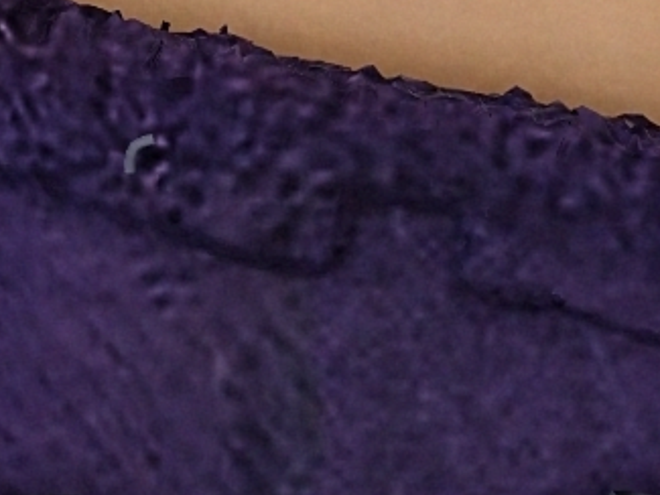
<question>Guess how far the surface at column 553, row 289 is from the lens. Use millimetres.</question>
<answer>About 110 millimeters</answer>
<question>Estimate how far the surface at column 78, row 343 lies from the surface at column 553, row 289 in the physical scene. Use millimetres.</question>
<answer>About 50 millimeters</answer>
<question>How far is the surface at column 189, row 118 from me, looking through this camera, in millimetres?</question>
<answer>About 107 millimeters</answer>
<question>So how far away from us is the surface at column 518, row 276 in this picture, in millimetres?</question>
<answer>About 109 millimeters</answer>
